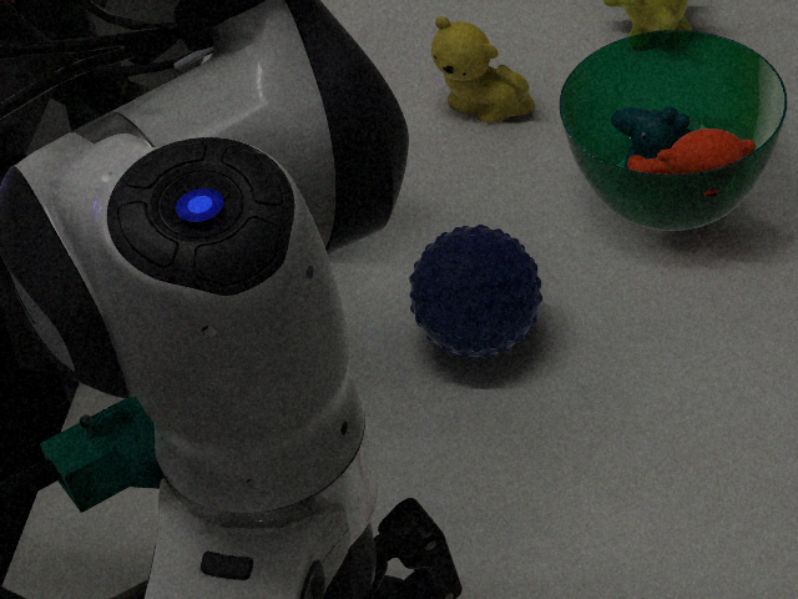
Input: From the yellow toy at pixel 489,84, how far is the dark blue ball at pixel 458,295?
Output: 25 centimetres
Input: What would you say the width of the yellow toy at pixel 489,84 is?
Output: 8 centimetres
Input: Edge to edge, how wide is the dark blue ball at pixel 458,295?
Output: 8 centimetres
